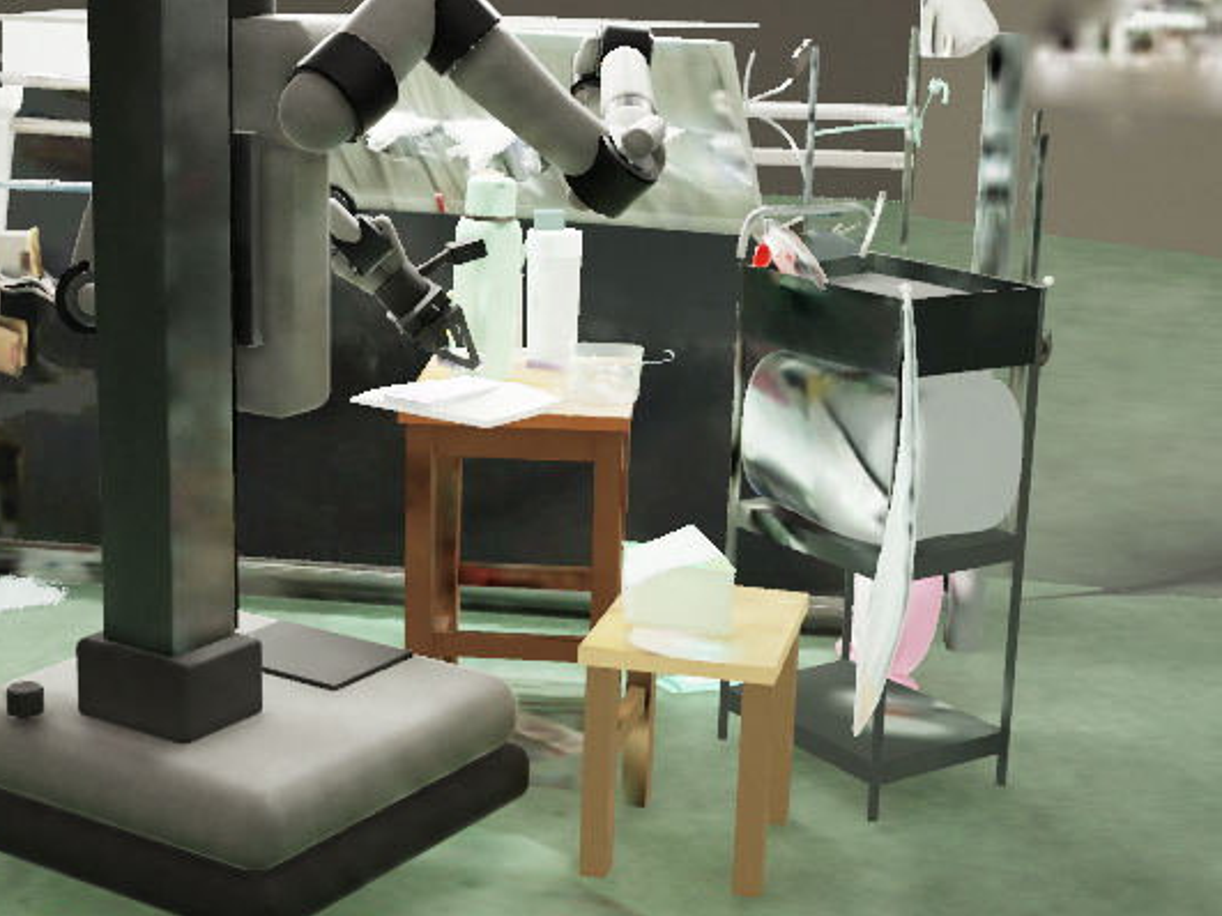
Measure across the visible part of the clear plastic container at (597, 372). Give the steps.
Real size: about 8.8 cm
Edge pixels: (566, 372), (639, 372)
Size in the image = 639 - 566 = 73 px
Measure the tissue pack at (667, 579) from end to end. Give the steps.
Real size: about 12.3 cm
Edge pixels: (621, 579), (733, 579)
Size in the image = 733 - 621 = 112 px
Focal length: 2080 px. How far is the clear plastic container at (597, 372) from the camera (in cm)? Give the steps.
Distance = focal length * real size / size in the image = 2080 * 8.8 / 73 = 250.7 cm
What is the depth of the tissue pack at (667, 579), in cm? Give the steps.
Distance = focal length * real size / size in the image = 2080 * 12.3 / 112 = 228.4 cm
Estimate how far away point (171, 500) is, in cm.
209.7
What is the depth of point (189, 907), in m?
2.055
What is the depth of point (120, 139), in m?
2.040
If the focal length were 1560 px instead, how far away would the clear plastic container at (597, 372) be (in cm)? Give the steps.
Distance = focal length * real size / size in the image = 1560 * 8.8 / 73 = 188.1 cm
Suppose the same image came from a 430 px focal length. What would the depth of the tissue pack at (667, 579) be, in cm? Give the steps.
Distance = focal length * real size / size in the image = 430 * 12.3 / 112 = 47.2 cm
